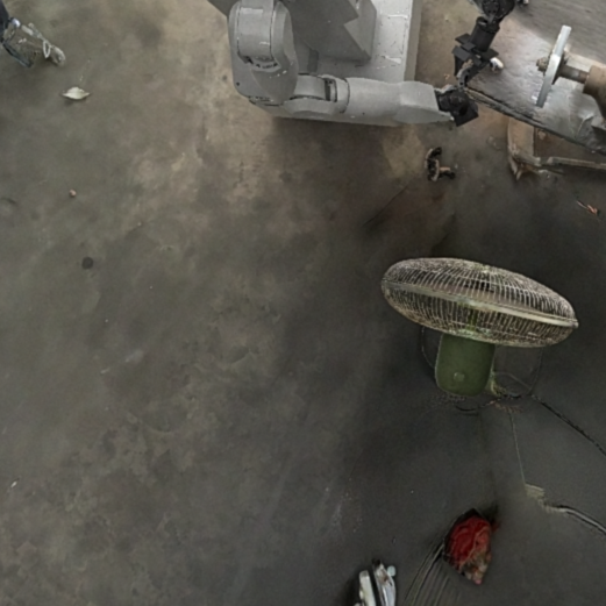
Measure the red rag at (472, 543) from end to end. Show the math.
Physical span: about 17.8 cm
Opposite edges: (456, 571), (486, 521)
Span in pixels = sqrt((486 - 456)^2 + (571 - 521)^2) = 58 px
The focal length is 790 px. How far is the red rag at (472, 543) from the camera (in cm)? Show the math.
Depth = focal length * physical span / span in pixels = 790 * 17.8 / 58 = 242.4 cm
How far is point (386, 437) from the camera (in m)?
2.533
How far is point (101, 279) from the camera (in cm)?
272.7
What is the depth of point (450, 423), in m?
2.507
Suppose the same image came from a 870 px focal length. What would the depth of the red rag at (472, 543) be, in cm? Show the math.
Depth = focal length * physical span / span in pixels = 870 * 17.8 / 58 = 267.0 cm
